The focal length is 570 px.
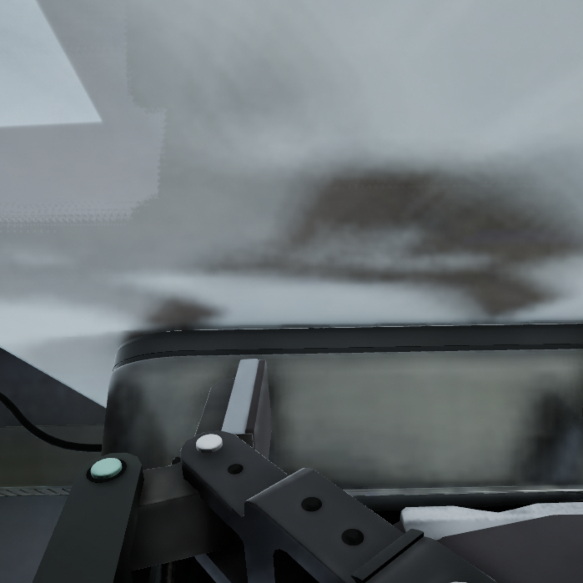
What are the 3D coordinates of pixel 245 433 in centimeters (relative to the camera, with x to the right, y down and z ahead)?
(-0.9, 2.9, 11.8)

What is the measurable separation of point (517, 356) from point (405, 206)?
7.9cm

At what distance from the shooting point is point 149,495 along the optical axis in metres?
0.10

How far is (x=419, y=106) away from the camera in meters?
0.09

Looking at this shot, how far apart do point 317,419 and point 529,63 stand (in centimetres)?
10.9

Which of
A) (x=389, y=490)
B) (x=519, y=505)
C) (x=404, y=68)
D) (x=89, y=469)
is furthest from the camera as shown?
(x=519, y=505)

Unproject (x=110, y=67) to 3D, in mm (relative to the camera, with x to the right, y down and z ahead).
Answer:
(-25, -30, 77)

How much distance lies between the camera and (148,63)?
3.01 inches

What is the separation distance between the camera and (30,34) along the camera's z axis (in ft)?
0.24

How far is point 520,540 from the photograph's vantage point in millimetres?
87

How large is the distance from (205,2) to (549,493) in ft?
0.64

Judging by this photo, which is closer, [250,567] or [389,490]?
[250,567]

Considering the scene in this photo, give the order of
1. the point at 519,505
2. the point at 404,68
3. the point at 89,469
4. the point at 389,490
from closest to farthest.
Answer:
the point at 404,68 < the point at 89,469 < the point at 389,490 < the point at 519,505

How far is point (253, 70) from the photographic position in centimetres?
7.8

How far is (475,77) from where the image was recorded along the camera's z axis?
0.261 ft

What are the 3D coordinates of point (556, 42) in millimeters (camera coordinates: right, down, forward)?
(35, -33, 74)

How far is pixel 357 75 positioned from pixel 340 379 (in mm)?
101

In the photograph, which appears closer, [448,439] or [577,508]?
[577,508]

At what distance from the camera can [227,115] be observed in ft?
0.28

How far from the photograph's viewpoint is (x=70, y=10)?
6.9cm

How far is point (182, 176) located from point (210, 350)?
78 millimetres

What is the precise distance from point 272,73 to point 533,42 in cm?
3.5

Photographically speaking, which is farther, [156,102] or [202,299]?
[202,299]
